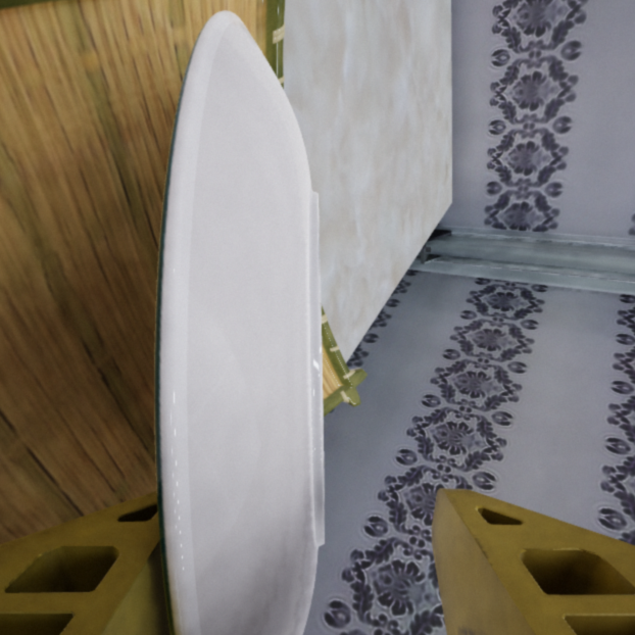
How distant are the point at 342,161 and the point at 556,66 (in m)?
0.258

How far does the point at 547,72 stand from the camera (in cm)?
43.6

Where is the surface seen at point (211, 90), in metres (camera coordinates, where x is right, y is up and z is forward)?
(-0.016, 0.035, 0.078)

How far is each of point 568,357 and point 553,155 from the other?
0.624ft

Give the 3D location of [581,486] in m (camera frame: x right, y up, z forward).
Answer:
(0.174, -0.111, 0.334)

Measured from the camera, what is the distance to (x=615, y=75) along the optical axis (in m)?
0.416

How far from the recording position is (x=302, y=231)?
0.326 ft

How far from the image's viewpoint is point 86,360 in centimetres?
15.6

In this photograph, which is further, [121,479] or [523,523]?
[121,479]

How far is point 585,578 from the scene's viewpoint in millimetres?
69

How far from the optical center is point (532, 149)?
47.7 centimetres

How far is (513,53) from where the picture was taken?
1.440 ft

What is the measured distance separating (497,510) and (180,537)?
4.8 centimetres

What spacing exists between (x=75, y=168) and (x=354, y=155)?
20.6 cm

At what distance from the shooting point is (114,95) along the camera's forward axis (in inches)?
5.69

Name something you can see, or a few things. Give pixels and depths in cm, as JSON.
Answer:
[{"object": "plate", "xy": [231, 137], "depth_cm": 7.9}]

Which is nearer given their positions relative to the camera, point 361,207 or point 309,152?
point 309,152

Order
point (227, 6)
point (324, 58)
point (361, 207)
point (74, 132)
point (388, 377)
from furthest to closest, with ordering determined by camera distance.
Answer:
point (388, 377), point (361, 207), point (324, 58), point (227, 6), point (74, 132)
